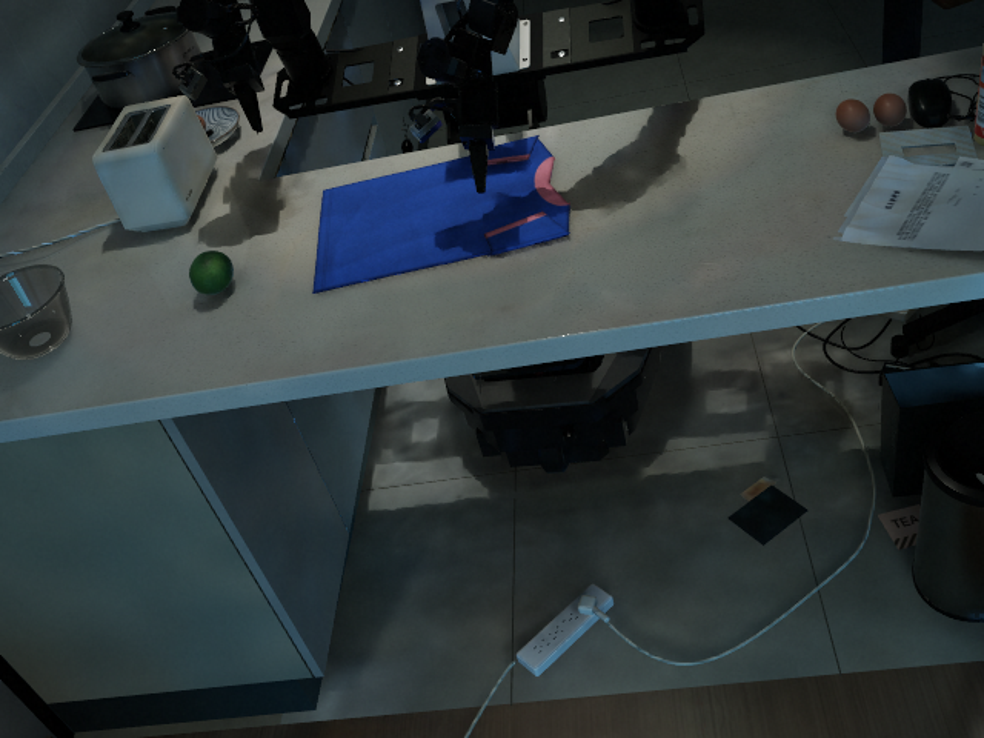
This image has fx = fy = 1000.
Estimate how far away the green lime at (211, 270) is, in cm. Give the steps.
Actual span: about 7.0 cm
Endpoints: (211, 250), (211, 294)
Apparent span = 294 - 250 = 44 px
Depth = focal length * actual span / apparent span = 1000 * 7.0 / 44 = 159.1 cm
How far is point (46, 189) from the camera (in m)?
2.039
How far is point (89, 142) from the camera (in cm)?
218.0
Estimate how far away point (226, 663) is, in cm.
186.2
